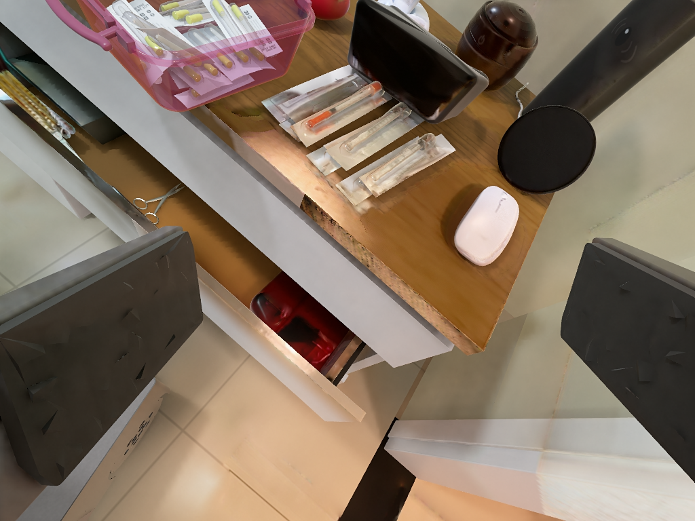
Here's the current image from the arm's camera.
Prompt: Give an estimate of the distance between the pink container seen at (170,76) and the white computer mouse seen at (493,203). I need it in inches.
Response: My estimate is 12.7 in.

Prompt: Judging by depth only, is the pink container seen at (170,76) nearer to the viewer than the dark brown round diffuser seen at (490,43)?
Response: Yes

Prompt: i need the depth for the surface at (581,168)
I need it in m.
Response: Maybe 0.395 m.

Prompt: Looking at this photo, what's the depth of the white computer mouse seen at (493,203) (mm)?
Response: Estimated at 361 mm.

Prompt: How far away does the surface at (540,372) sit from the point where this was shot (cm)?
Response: I'd say 75.1 cm.

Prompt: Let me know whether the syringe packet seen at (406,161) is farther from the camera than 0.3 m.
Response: Yes

